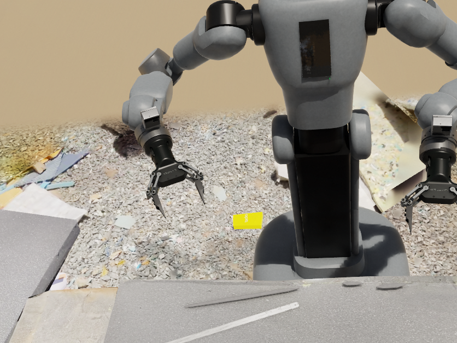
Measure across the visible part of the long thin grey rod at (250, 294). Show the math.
True size ~ 24.8 cm
Edges: (184, 306), (299, 287)
Apparent size = sqrt((299 - 184)**2 + (306 - 287)**2) = 117 px
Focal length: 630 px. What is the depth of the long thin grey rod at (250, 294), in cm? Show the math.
Distance from the camera = focal length * true size / apparent size = 630 * 24.8 / 117 = 133.5 cm
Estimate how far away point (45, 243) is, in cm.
189.5
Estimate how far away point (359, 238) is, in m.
2.214
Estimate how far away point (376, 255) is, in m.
2.241
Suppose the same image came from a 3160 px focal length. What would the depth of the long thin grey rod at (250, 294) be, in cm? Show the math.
Distance from the camera = focal length * true size / apparent size = 3160 * 24.8 / 117 = 669.8 cm
